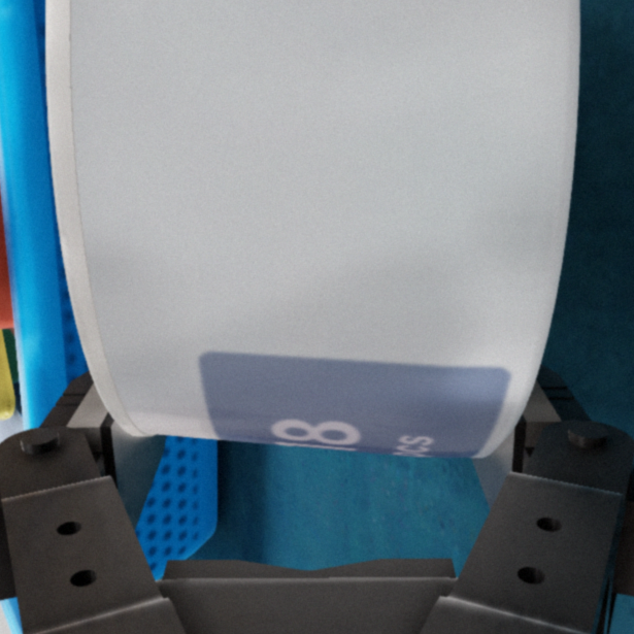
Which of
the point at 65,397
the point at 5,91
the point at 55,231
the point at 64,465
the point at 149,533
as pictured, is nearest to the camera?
the point at 64,465

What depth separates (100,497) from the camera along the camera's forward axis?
9.1 centimetres

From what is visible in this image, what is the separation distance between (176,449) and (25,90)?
0.141m

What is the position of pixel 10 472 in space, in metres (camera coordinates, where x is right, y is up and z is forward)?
(-0.039, -0.020, 0.106)

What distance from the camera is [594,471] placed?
0.104m

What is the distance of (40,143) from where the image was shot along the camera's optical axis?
0.226 metres

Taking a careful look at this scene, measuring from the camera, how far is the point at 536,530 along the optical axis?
0.275 ft

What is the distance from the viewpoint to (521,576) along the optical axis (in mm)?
78

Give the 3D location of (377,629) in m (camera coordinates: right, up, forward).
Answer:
(0.006, -0.030, 0.079)

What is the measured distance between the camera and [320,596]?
0.084 metres

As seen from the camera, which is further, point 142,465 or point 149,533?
point 149,533

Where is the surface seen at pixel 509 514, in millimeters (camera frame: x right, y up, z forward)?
(20, -20, 86)

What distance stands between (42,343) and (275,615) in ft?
0.574

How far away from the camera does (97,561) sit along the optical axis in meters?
0.080

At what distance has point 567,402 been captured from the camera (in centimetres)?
13.5

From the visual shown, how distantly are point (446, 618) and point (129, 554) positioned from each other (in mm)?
32

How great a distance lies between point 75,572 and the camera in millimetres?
78

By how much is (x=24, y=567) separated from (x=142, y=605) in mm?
16

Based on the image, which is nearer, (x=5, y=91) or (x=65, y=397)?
(x=65, y=397)

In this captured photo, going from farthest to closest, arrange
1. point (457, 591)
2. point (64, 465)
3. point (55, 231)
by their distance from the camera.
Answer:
1. point (55, 231)
2. point (64, 465)
3. point (457, 591)

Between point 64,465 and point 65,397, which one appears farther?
point 65,397

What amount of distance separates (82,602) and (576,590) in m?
0.044
